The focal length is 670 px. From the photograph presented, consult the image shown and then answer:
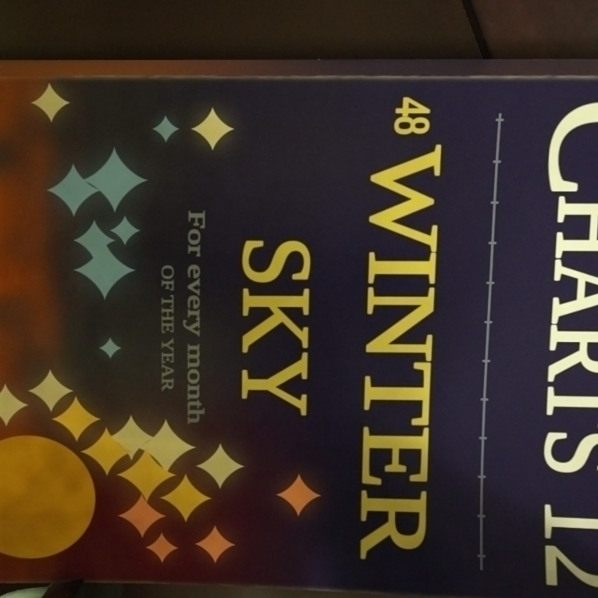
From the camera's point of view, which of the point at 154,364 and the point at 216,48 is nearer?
the point at 154,364

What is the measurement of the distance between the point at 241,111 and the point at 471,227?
0.050 m

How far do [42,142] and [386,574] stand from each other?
10.9 centimetres

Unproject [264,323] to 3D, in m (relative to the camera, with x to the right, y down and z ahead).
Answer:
(-0.007, 0.005, 0.133)

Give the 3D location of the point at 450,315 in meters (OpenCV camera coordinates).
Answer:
(0.030, 0.003, 0.132)

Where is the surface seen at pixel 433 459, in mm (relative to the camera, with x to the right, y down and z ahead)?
(27, 32, 135)

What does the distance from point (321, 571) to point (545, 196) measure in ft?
0.286

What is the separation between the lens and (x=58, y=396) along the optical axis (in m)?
0.135

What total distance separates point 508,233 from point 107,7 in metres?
0.103

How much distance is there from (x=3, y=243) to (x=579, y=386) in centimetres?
11.7

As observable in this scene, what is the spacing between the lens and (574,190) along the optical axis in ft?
0.424

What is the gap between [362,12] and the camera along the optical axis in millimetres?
153

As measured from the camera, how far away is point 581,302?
13.1 centimetres

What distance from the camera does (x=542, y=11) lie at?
0.155 meters

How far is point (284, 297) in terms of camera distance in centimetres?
13.2

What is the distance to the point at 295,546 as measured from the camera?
13.7 cm

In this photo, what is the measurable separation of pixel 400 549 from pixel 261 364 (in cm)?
4.7

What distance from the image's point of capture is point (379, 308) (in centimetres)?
13.2

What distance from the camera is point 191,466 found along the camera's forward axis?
137 mm

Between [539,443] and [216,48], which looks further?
[216,48]

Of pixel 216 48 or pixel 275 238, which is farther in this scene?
pixel 216 48
